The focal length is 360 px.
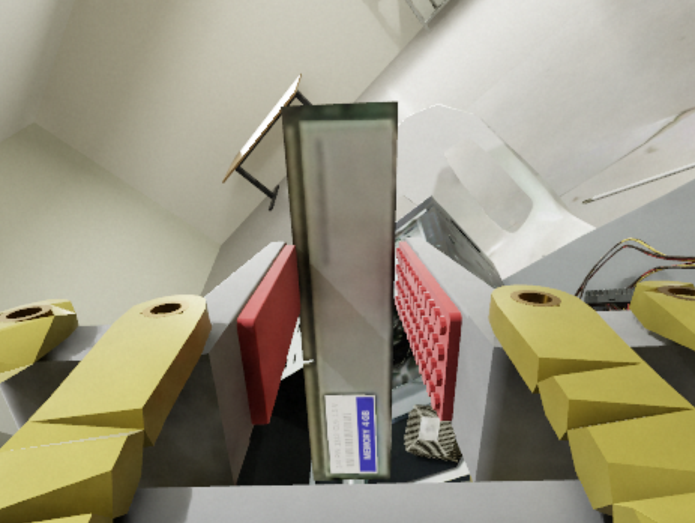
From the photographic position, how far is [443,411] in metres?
0.062

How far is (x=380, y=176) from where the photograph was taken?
0.104 metres

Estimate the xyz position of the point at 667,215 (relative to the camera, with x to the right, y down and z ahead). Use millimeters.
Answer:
(365, -49, 430)

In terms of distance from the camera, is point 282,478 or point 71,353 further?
point 282,478

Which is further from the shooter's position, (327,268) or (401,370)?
(401,370)

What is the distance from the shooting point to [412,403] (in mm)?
507

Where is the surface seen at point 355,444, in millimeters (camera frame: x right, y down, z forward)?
(3, 70, 130)

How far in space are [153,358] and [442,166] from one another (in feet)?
3.368

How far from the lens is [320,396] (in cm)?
12.4

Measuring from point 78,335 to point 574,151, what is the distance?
75.73 inches

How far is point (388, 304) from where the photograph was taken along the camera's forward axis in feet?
0.377

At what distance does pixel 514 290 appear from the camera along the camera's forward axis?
5.1 centimetres

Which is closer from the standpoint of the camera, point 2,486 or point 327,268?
point 2,486

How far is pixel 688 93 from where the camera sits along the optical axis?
1.391 m

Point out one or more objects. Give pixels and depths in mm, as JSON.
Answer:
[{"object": "ram stick", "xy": [349, 254], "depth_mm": 110}]

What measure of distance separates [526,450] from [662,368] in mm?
20

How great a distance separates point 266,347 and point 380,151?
0.211 ft

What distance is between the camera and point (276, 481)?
20.38 inches
